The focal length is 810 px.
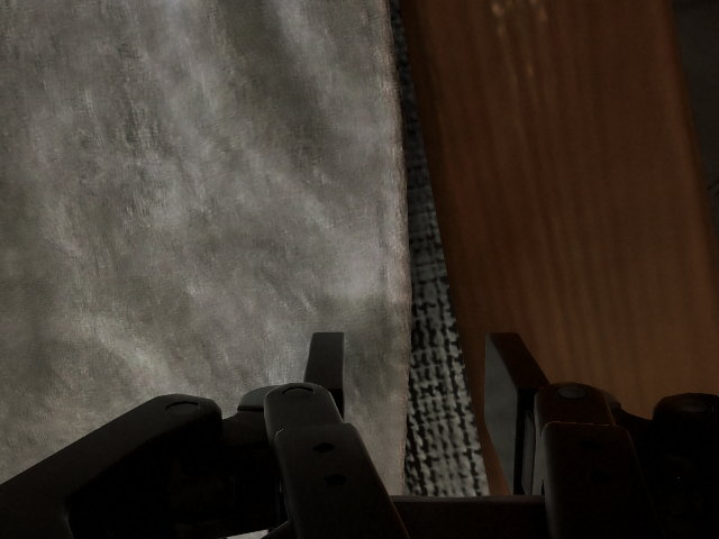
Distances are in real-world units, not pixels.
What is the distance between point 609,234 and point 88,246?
0.126m

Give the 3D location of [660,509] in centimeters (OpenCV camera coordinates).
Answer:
(4.8, 3.9, 13.0)

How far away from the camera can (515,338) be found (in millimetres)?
174

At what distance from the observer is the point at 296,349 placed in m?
0.194

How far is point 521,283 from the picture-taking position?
0.656ft

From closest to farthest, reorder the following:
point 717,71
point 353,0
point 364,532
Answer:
point 364,532, point 353,0, point 717,71

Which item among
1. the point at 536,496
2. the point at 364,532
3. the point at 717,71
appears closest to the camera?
the point at 364,532

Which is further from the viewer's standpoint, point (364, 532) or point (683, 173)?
point (683, 173)

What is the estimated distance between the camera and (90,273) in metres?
0.192

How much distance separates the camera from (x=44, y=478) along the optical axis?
0.351 feet

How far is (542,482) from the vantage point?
11.3cm

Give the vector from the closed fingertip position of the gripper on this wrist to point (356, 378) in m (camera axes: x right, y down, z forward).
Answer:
(-0.013, 0.002, 0.004)

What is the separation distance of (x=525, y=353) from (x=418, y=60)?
73mm

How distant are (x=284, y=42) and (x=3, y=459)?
0.120 m

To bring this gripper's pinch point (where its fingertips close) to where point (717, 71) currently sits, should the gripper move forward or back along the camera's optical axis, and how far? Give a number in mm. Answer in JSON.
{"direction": "forward", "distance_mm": 614}

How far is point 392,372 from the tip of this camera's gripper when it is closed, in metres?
0.006

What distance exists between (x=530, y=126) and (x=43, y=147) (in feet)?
0.374

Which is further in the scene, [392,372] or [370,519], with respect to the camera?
[392,372]

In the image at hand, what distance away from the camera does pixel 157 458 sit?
11.9 cm

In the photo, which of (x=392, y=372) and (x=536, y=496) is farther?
(x=392, y=372)

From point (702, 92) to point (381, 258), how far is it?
2.364 feet

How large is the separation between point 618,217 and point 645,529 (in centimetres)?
12.2

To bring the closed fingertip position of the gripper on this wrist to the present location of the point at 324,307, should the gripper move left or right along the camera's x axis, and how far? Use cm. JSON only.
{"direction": "left", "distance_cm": 2.1}

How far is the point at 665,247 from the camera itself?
0.198 m

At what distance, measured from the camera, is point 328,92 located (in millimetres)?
183

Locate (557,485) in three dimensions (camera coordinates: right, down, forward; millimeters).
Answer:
(24, 26, 97)

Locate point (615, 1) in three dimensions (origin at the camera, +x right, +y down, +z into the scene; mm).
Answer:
(59, -62, 186)
